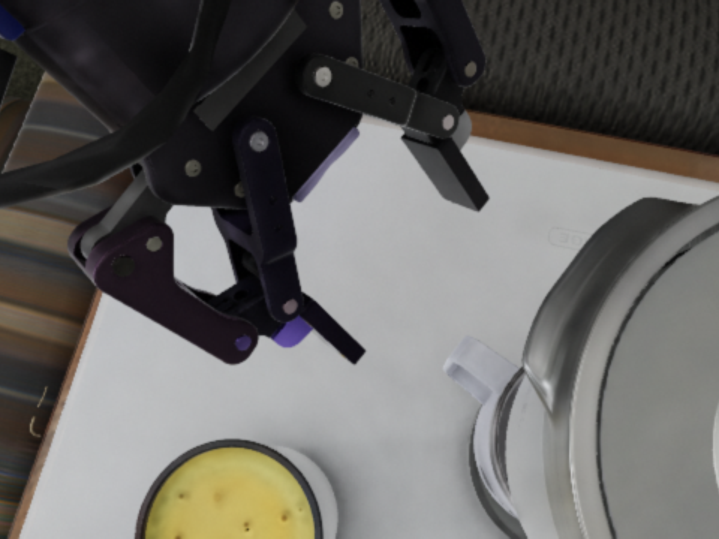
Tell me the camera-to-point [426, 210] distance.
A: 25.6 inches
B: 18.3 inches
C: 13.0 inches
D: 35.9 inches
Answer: B
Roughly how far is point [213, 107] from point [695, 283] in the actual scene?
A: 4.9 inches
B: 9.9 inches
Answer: A
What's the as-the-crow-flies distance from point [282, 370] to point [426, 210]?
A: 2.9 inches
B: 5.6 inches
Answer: B
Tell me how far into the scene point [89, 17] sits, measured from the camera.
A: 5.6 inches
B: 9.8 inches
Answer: A
